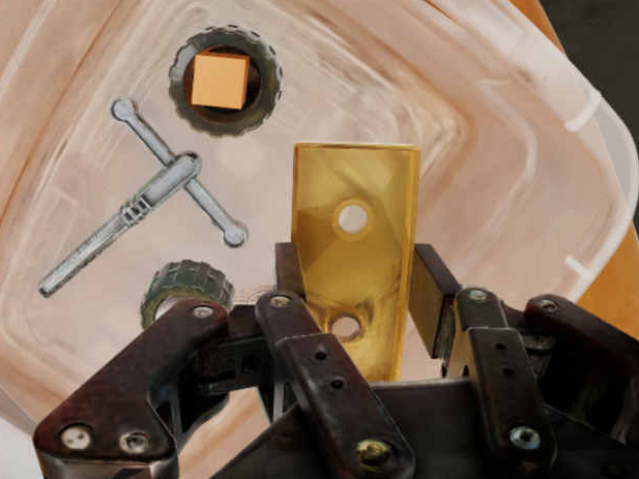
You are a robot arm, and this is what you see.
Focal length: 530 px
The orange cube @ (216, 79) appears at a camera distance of 24.6 centimetres.
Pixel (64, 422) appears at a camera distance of 7.8 centimetres.
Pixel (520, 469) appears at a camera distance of 7.3 centimetres.
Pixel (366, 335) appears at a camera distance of 18.4 centimetres.
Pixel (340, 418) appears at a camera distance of 8.2 centimetres.
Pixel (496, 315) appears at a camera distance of 12.3 centimetres.
